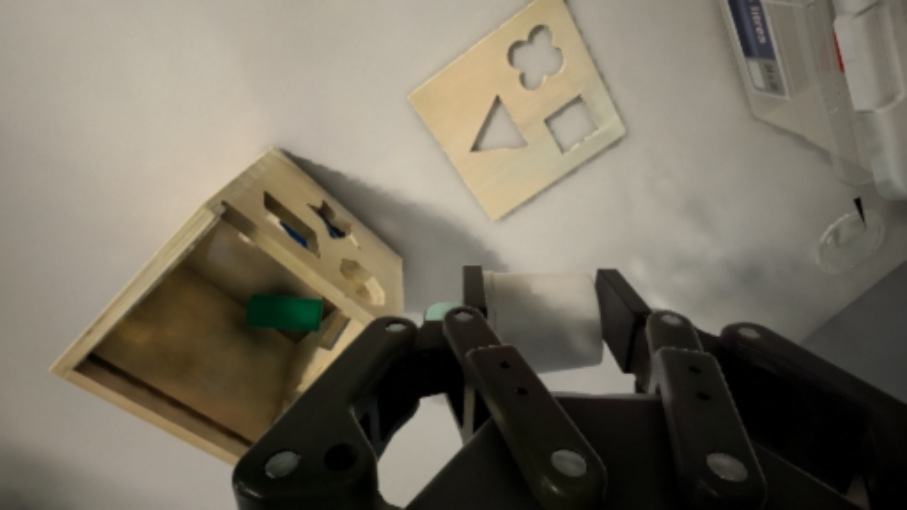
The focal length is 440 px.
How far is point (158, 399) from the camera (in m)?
0.27
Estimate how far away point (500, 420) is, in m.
0.08
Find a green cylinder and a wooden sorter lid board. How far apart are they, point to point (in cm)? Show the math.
Green cylinder: at (275, 307), depth ≈ 36.9 cm
Wooden sorter lid board: at (449, 119), depth ≈ 34.6 cm
Gap in the image plane ≈ 20.9 cm
Depth gap = 36.9 - 34.6 = 2.3 cm
Total distance = sqrt(gap in the image plane^2 + depth gap^2) = sqrt(20.9^2 + 2.3^2) = 21.0 cm
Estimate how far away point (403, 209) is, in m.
0.38
